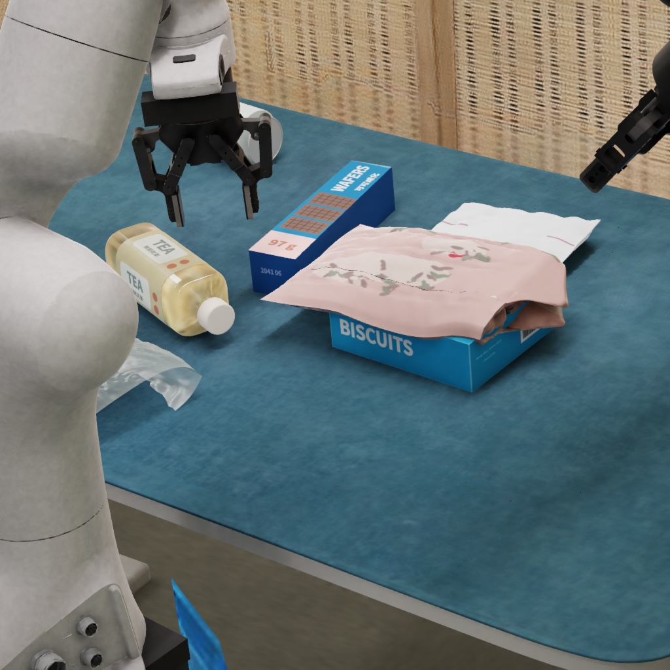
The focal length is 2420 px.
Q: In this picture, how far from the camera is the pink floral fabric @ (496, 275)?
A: About 7.5 ft.
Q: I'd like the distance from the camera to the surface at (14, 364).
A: About 5.7 ft.
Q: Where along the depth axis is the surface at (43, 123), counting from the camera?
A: About 5.7 ft.
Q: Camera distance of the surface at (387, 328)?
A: About 7.6 ft.
